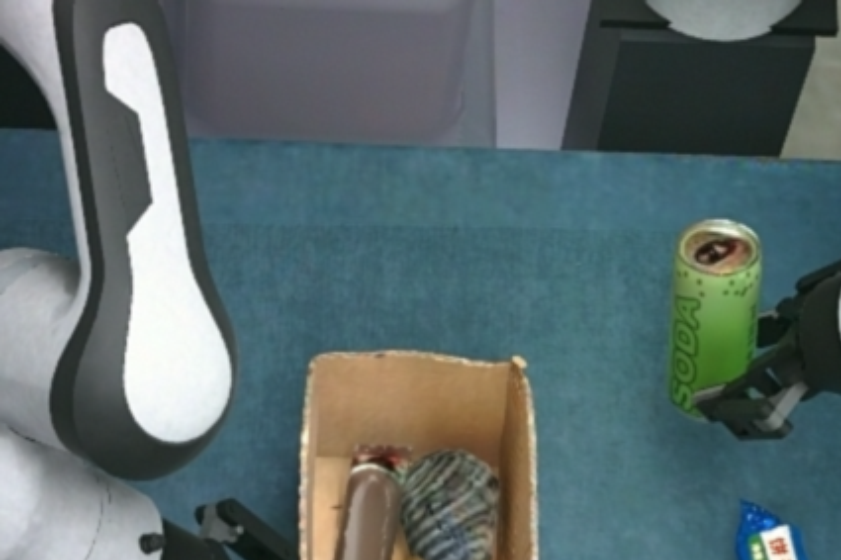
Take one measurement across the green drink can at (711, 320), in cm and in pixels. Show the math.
Actual size ≈ 5.4 cm
Edge pixels: (670, 318), (757, 324)
Size in pixels = sqrt((757 - 670)^2 + (324 - 318)^2) = 87 px
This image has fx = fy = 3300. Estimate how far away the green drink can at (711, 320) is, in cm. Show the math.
Depth = focal length * actual size / size in pixels = 3300 * 5.4 / 87 = 204.8 cm
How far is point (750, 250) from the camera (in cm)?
203.2
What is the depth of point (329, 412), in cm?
210.6
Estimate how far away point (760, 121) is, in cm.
245.2
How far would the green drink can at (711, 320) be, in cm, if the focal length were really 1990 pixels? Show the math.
Depth = focal length * actual size / size in pixels = 1990 * 5.4 / 87 = 123.5 cm
